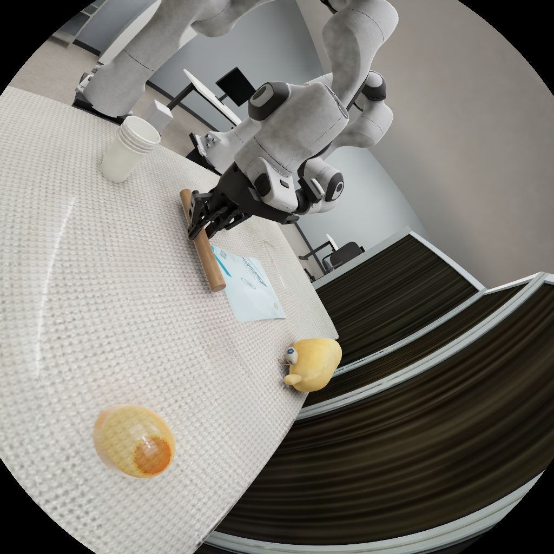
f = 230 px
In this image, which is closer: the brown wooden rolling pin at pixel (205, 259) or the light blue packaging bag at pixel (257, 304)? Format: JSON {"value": "brown wooden rolling pin"}
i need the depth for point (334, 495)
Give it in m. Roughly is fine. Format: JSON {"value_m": 0.24}
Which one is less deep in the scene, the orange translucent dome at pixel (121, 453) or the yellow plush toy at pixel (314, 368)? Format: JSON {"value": "orange translucent dome"}
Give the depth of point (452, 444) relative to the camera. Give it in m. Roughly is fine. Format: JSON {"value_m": 0.20}
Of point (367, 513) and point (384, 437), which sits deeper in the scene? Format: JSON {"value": "point (384, 437)"}
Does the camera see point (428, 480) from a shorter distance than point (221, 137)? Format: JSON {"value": true}
